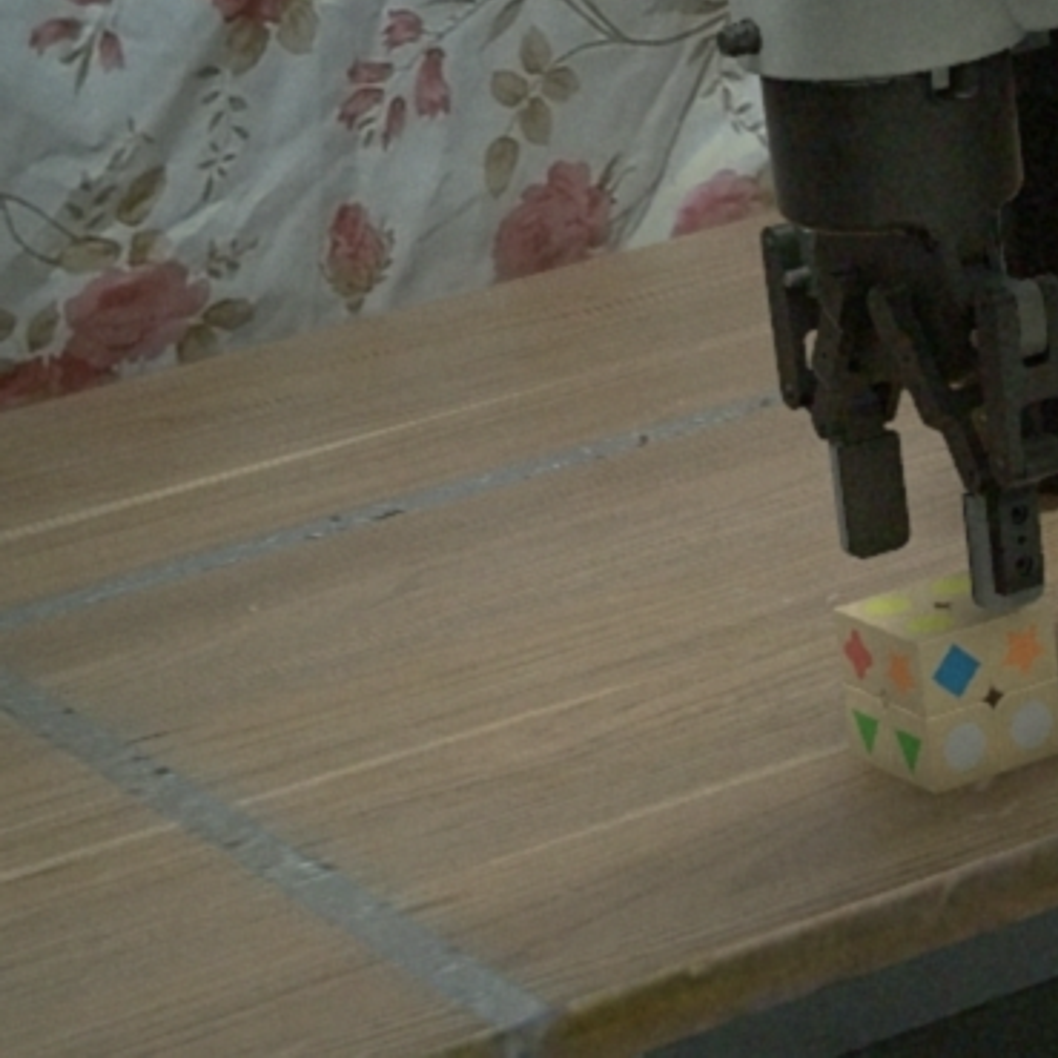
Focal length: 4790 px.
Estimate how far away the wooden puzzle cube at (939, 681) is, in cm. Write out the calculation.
Actual size ~ 6.9 cm
Edge pixels: (843, 693), (1057, 668)
Size in the image = sqrt((1057 - 843)**2 + (693 - 668)**2) = 215 px
Depth = focal length * actual size / size in the image = 4790 * 6.9 / 215 = 153.7 cm
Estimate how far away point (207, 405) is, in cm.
197.9
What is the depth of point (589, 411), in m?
1.909
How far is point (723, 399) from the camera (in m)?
1.904
